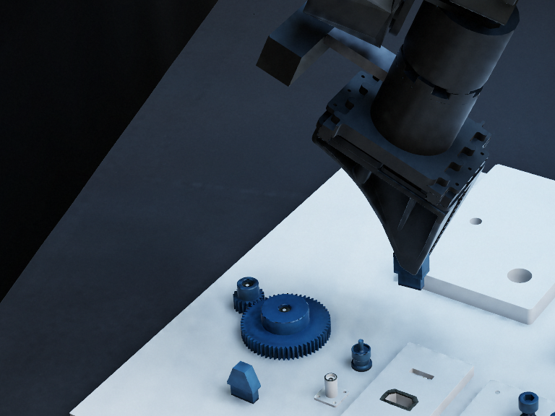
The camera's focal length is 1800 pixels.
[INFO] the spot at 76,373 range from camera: 1.22 meters
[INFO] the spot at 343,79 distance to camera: 1.53 meters
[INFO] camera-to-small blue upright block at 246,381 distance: 1.16 meters
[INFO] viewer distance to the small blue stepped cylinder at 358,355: 1.19 meters
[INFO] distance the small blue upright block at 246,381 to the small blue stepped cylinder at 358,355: 0.08 meters
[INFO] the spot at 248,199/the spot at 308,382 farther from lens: The spot at 248,199
